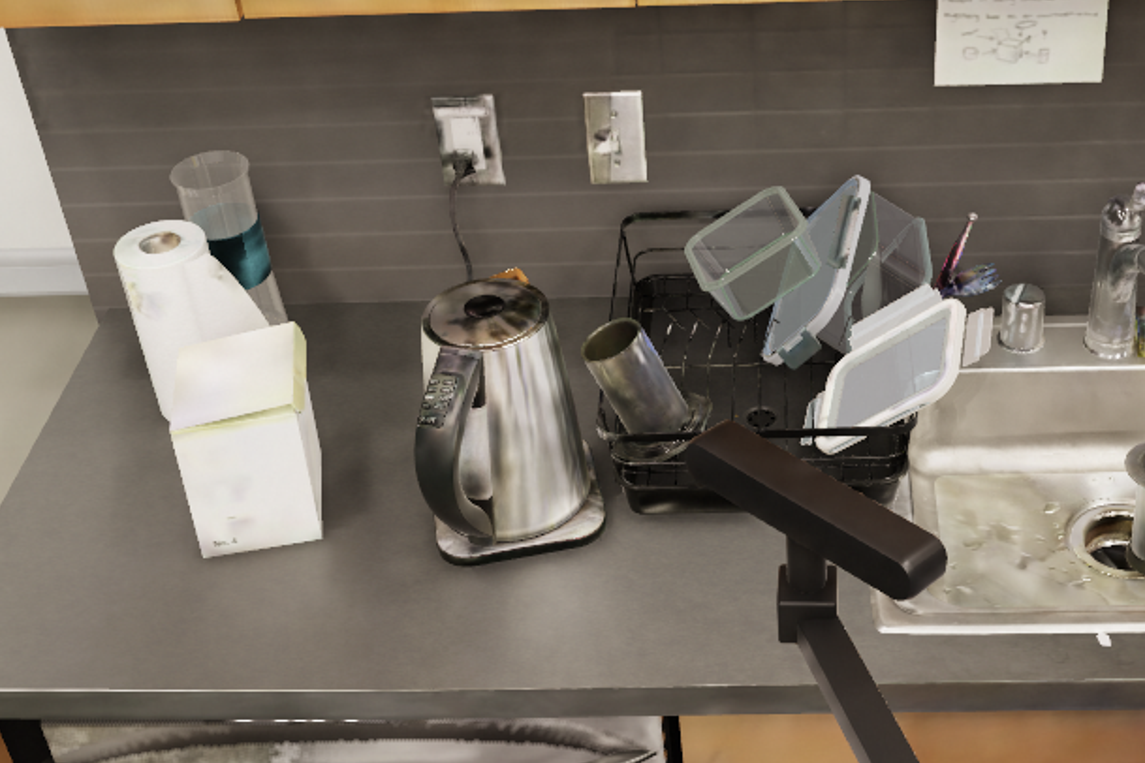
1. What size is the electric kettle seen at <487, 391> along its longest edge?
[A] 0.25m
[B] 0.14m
A
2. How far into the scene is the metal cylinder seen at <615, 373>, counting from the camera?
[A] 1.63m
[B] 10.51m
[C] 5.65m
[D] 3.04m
A
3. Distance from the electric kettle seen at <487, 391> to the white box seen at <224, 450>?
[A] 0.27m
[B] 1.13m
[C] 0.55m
A
